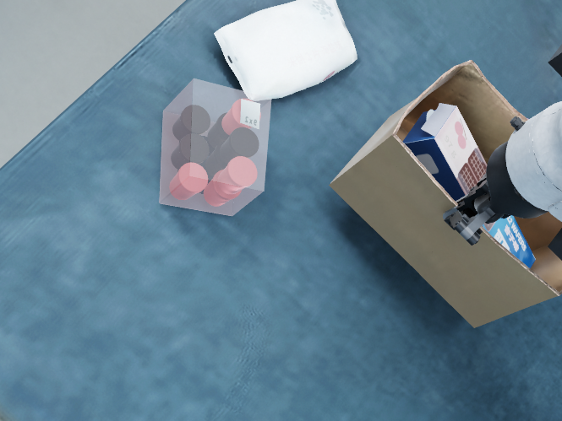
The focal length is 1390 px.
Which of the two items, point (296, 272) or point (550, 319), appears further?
point (550, 319)

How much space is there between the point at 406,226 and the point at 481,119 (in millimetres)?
138

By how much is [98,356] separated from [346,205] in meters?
0.35

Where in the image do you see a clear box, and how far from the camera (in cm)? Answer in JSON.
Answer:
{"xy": [241, 120], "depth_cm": 144.1}

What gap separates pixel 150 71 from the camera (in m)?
1.50

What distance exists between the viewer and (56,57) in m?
2.30

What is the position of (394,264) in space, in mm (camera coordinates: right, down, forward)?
(127, 61, 1562)

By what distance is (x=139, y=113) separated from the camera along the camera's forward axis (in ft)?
4.86

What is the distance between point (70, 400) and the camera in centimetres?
135.0

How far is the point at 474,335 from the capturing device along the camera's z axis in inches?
62.17

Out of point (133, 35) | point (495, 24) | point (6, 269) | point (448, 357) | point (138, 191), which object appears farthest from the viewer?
point (133, 35)

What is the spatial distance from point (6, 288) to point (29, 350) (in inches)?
2.55

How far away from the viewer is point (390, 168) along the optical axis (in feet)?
4.64

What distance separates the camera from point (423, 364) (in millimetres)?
1537

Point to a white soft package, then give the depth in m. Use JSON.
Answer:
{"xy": [277, 59], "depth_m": 1.536}

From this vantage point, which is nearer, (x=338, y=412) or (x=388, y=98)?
(x=338, y=412)

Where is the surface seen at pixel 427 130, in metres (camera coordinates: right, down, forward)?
(0.149, -0.082, 1.417)

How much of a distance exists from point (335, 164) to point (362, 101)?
0.09 m

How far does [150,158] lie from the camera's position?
57.91 inches
